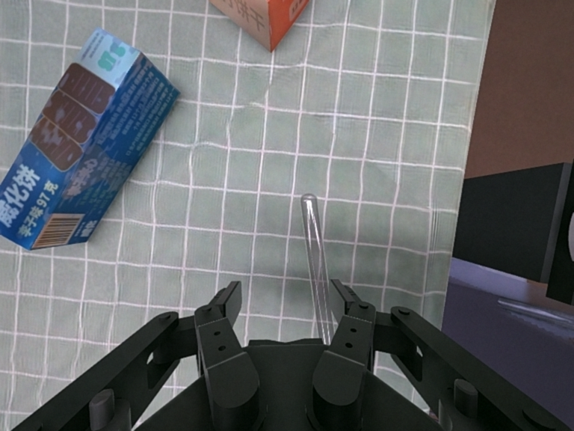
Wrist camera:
> The clear glass test tube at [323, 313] sits on which side of the fingers, left or right?
right
> What planar move lines the claw up with the blue cookie box at [73, 194], no forward motion (centimetres)? A rough figure will do. Write numbers in words.
left by twenty centimetres, up by eight centimetres
> Before grasping the spot at pixel [42, 143], what lateral and vertical alignment move is needed (centimetres)? A rough figure will do. Write numbers in words.
left by twenty-one centimetres, up by twelve centimetres
> What's the spacing between the jaw tips and the spot at pixel [148, 22] (centimetres)? A rough figure will do. Write numbers in words.
thirty-two centimetres
